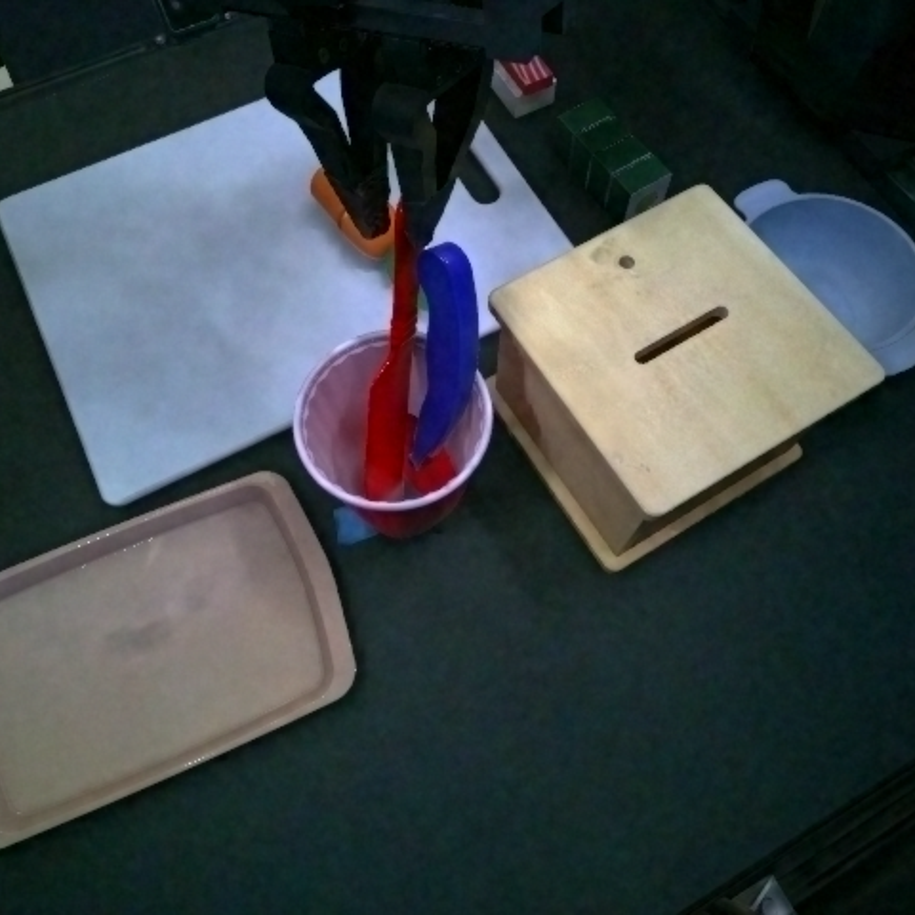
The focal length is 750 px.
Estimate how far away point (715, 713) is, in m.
0.422
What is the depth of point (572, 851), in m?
0.397
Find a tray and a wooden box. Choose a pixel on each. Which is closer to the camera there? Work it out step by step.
Tray: pixel (208, 572), depth ≈ 45.7 cm
Wooden box: pixel (624, 431), depth ≈ 37.2 cm
Comparison: 37.2 < 45.7
Closer to the camera: wooden box
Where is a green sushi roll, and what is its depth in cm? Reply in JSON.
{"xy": [609, 157], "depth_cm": 53.4}
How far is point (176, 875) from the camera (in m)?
0.395
